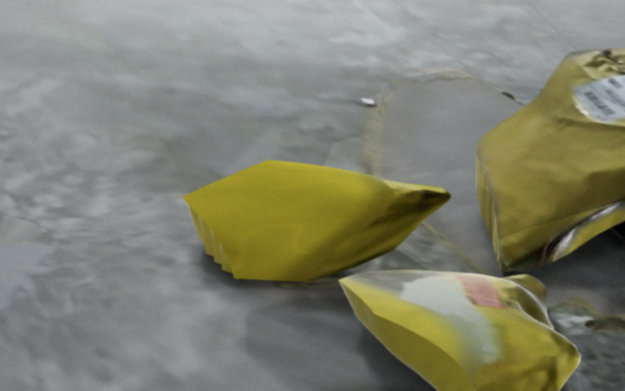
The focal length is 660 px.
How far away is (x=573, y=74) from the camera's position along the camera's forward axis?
0.962 metres

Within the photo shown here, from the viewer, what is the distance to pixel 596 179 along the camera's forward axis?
0.821 meters

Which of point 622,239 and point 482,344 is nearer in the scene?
point 482,344

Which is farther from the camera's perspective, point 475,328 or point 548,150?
point 548,150

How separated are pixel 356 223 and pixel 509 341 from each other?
22.5 centimetres

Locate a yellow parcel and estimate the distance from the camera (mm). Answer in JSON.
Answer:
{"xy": [325, 234], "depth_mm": 772}

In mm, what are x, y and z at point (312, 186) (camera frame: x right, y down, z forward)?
(0, -11, 787)

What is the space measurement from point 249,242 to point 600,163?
451 millimetres

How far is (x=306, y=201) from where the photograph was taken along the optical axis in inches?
30.75

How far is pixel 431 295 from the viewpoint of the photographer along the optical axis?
26.69 inches

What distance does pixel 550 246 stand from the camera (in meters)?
0.814

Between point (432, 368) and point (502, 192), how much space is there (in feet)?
1.008

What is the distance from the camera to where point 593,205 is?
2.675 ft

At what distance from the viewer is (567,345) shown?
1.992 feet

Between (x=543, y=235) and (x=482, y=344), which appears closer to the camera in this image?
(x=482, y=344)

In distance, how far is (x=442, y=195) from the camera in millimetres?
761

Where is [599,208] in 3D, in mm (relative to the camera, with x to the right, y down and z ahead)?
(355, 17, 816)

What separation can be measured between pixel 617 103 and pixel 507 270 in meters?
0.289
